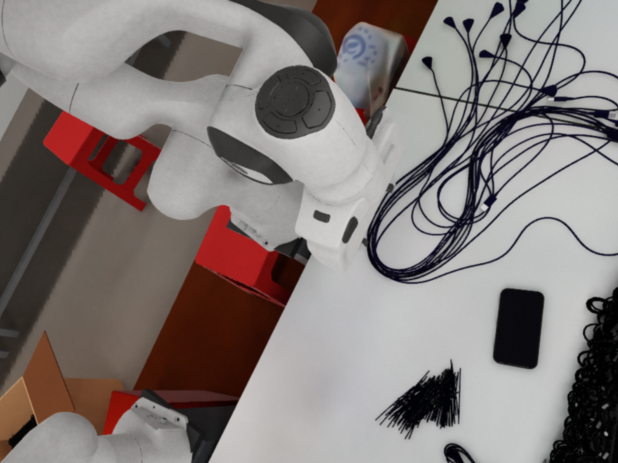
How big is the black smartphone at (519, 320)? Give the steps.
Physical size ≈ 14.0 cm
Edges: (514, 366), (523, 289)
Size in the image = √((523 − 514)² + (366 − 289)²) = 78 px
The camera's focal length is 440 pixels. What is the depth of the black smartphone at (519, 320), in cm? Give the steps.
Depth = focal length × physical size / size in the image = 440 × 14.0 / 78 = 79.0 cm
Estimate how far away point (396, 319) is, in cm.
89.3
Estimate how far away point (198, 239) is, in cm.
212.5
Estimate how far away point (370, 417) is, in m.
0.87
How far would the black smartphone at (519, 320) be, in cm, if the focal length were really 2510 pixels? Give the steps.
Depth = focal length × physical size / size in the image = 2510 × 14.0 / 78 = 450.5 cm
